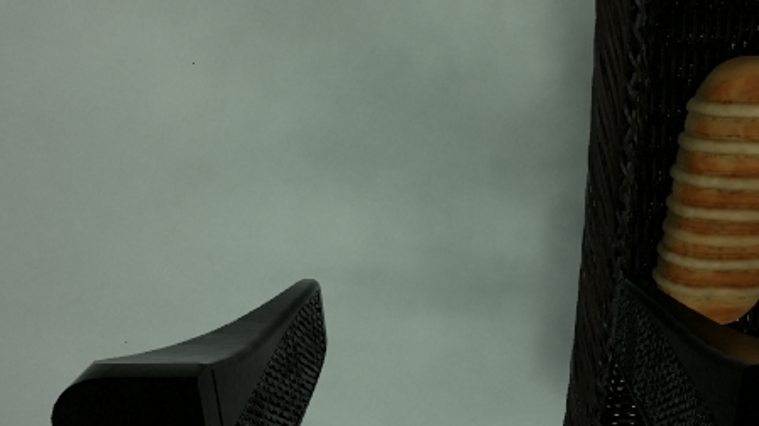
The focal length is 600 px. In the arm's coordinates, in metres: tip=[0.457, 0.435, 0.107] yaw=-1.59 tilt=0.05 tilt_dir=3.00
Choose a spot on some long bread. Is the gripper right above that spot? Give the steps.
Long bread: pixel (749, 146)
Where the gripper would land: (470, 133)
Gap right in the image ~ 0.135 m
Gap up in the image ~ 0.008 m (as if seen from straight overhead; perspective puts the point's pixel below the landing spot)
Image right, in the arm's axes = (cos(yaw), sin(yaw)) = (cos(-1.59), sin(-1.59)) = (-0.019, -1.000)
Image up, in the arm's axes = (-sin(yaw), cos(yaw)) = (1.000, -0.019)
Move = gap right * image right + gap up * image up = 0.135 * (-0.019, -1.000) + 0.008 * (1.000, -0.019) = (0.005, -0.135) m
New position = tip + move = (0.457, 0.435) + (0.005, -0.135) = (0.462, 0.300) m
Length of the move = sqrt(0.005**2 + (-0.135)**2) = 0.135 m
Lined up (within 0.02 m)? 0.135 >= 0.02, so no
